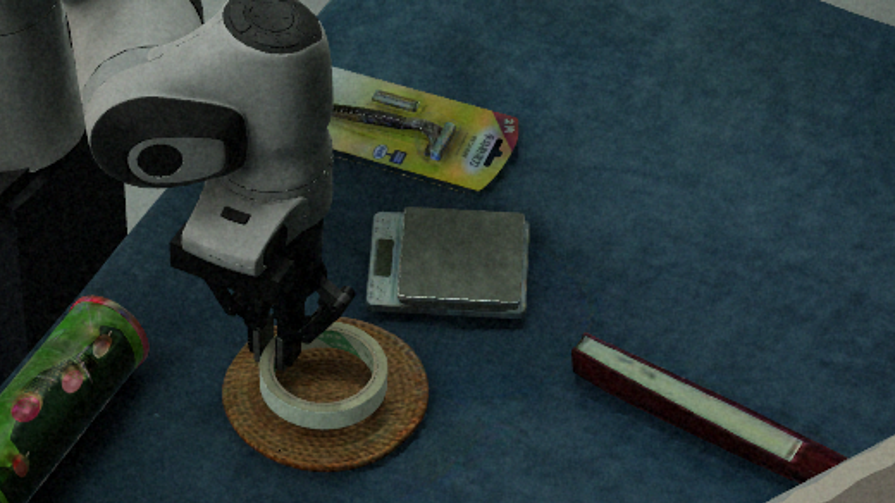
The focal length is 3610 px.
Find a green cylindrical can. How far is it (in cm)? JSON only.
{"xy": [69, 390], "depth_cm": 273.5}
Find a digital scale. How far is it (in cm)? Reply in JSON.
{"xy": [443, 240], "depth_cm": 290.8}
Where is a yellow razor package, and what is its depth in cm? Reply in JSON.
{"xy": [441, 145], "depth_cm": 298.1}
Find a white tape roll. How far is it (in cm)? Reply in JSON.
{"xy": [317, 414], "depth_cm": 275.6}
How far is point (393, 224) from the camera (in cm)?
293.1
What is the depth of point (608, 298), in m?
2.90
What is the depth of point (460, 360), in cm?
284.8
